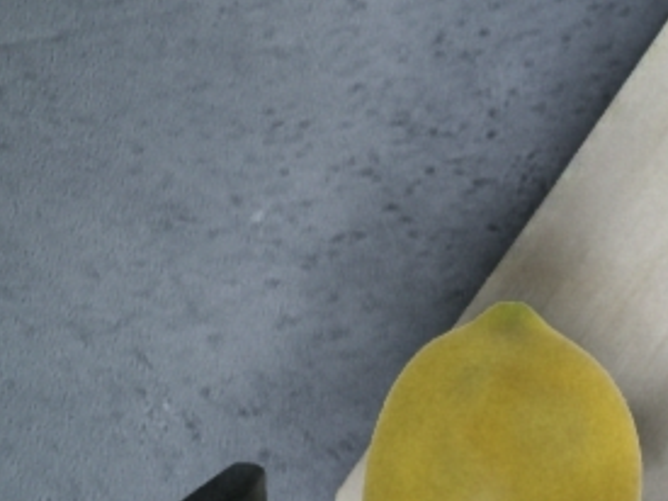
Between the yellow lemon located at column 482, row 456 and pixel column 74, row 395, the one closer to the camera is the yellow lemon located at column 482, row 456.
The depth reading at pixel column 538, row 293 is 0.177 m.
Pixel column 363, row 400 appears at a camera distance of 0.217 m.
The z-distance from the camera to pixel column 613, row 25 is 0.198 m.
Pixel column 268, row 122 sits 0.249 m from the camera.
